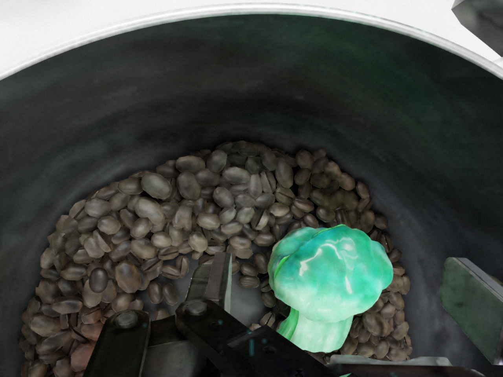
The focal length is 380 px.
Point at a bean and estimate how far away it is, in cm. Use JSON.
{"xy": [98, 274], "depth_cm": 16.2}
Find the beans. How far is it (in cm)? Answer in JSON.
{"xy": [256, 213], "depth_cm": 18.1}
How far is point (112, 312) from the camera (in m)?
0.17
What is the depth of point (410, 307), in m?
0.20
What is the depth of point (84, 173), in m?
0.17
